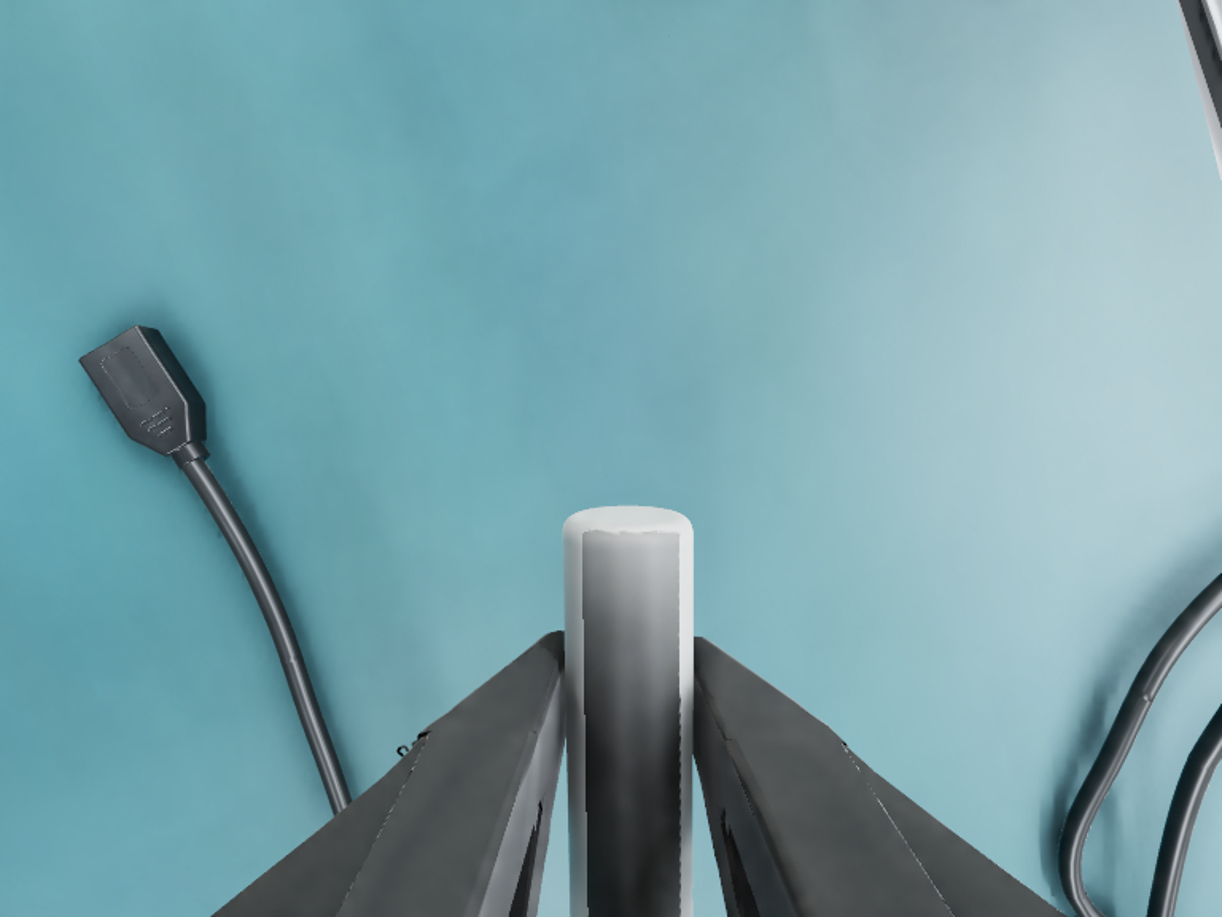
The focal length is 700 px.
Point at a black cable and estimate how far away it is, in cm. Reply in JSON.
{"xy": [1117, 744], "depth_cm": 17.9}
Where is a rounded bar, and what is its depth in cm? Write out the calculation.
Pixel: (611, 577)
Endpoints: (566, 711), (692, 711)
Apparent size = 692 − 566 = 126 px
True size ≈ 1.5 cm
Distance from the camera = focal length × true size ÷ apparent size = 700 × 1.5 ÷ 126 = 8.3 cm
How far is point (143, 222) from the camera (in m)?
0.179
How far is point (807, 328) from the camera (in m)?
0.181
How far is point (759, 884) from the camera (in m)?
0.061
